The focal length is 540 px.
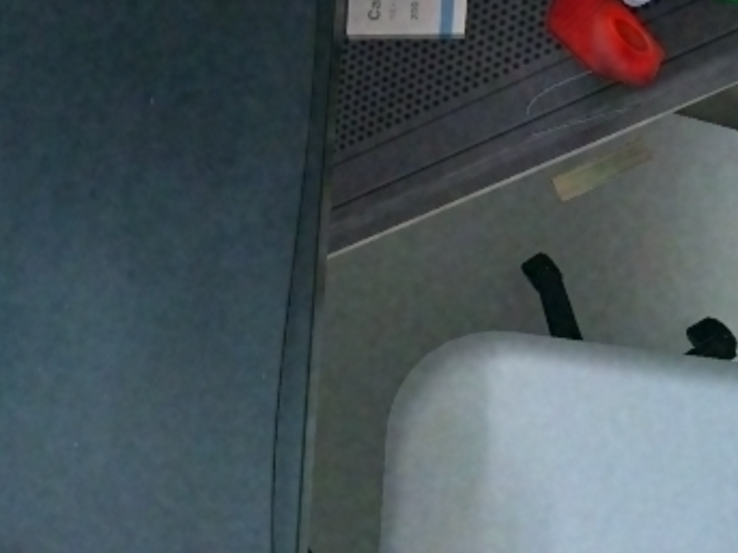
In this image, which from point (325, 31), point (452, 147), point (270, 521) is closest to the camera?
point (325, 31)

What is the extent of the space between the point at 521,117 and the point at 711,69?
4.81 inches

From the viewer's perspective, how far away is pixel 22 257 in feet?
0.808

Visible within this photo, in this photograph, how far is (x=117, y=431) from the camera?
250mm

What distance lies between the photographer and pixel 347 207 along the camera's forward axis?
0.377 metres

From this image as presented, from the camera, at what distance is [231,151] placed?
0.230 m

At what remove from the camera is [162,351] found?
0.798 ft

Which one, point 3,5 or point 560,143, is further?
point 560,143

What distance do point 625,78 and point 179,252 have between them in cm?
28.7

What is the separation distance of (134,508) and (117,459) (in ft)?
0.078

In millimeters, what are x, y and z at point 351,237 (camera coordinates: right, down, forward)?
(-15, -32, 412)

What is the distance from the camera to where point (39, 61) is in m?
0.235

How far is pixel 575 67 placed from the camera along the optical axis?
351 mm

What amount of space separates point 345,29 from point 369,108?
0.059 m

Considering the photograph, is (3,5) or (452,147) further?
(452,147)

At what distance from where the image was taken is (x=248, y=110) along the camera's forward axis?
227mm

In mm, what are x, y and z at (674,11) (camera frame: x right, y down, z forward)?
(189, -167, 342)

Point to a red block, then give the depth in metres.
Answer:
(573, 18), 0.338 metres
